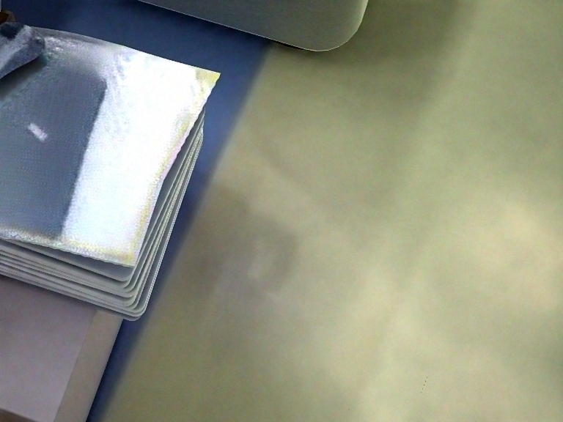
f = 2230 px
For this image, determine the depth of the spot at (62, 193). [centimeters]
~244 cm
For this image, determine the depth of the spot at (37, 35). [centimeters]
~250 cm
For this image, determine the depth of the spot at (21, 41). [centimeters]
~249 cm
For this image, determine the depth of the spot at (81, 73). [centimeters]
~251 cm
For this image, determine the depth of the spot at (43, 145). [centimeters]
~246 cm
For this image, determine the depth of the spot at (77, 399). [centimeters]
~272 cm
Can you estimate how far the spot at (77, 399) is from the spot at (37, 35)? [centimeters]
~48 cm
